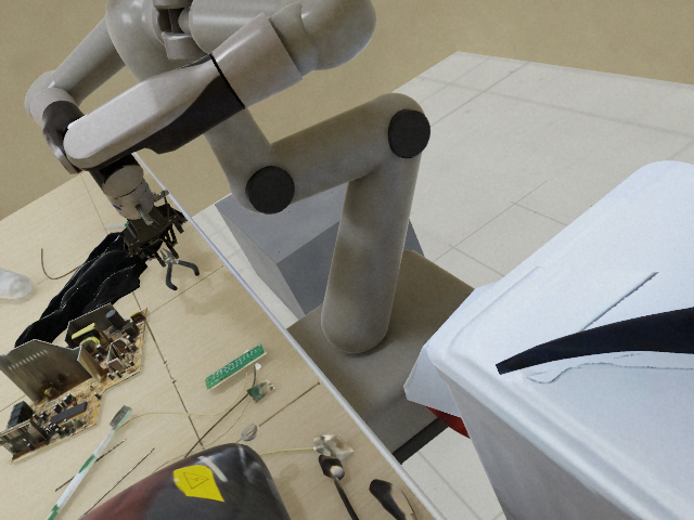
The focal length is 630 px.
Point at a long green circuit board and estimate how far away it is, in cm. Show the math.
Position in the image: (227, 372)
Edge pixels: (206, 385), (263, 348)
Size in the image = √((263 - 206)² + (385 - 348)²) = 68 px
Physical size ≈ 9.5 cm
Depth = focal length · physical size / size in the image = 630 · 9.5 / 68 = 88.0 cm
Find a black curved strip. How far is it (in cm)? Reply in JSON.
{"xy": [678, 326], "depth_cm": 73.5}
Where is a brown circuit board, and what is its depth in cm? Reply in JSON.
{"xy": [61, 384], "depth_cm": 102.9}
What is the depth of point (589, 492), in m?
0.684
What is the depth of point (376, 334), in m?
1.592
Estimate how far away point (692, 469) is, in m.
0.614
